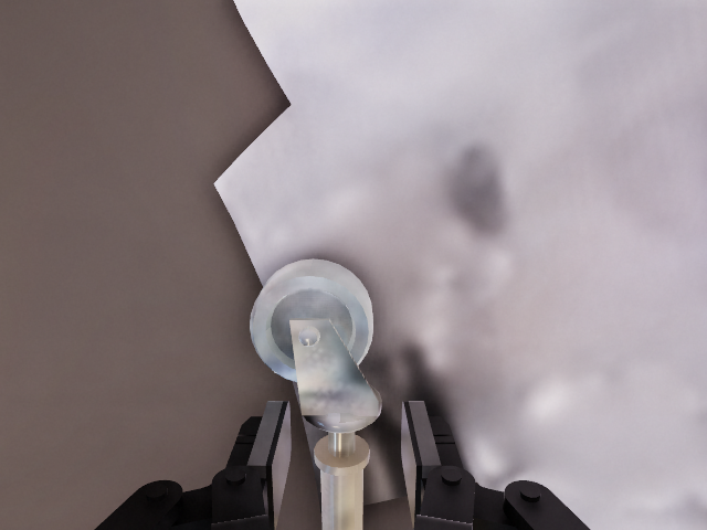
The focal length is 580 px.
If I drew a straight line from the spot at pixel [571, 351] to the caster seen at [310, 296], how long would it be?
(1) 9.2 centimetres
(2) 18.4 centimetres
1
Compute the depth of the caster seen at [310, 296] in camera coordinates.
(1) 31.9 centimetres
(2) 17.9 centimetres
2
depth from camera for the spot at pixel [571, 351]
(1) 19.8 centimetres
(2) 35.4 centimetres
1
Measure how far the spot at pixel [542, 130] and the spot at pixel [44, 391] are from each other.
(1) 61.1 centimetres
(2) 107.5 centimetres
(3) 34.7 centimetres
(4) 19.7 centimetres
4
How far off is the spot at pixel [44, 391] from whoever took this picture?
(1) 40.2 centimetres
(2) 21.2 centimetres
2
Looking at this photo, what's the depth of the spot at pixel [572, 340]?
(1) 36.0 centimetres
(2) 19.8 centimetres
2
